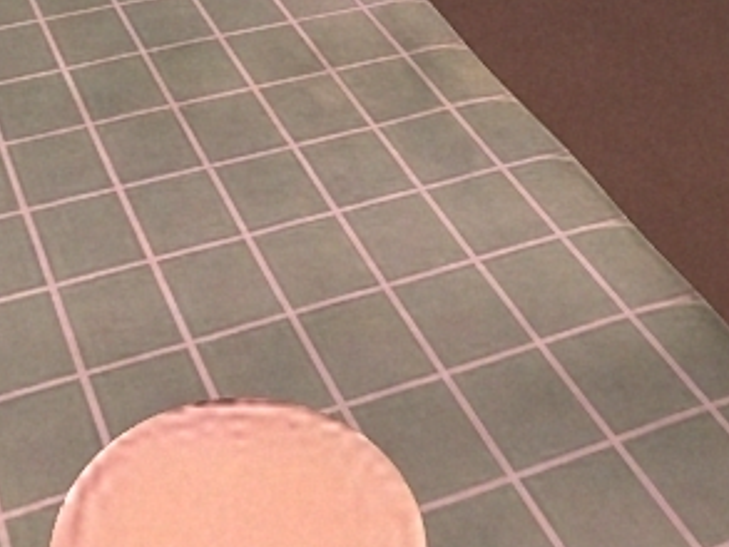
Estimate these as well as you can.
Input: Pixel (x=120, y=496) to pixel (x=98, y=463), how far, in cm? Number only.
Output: 1.0
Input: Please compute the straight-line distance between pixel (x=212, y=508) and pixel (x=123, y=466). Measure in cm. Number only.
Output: 2.3
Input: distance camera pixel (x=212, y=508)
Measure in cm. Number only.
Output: 20.1
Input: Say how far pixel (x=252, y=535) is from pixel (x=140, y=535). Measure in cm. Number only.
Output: 2.3
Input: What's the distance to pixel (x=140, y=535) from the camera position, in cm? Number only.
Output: 19.5
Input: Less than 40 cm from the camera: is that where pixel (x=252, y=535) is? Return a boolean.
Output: true
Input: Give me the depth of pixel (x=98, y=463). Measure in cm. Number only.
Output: 20.7
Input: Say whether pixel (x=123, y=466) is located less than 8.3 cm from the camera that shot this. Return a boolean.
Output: false
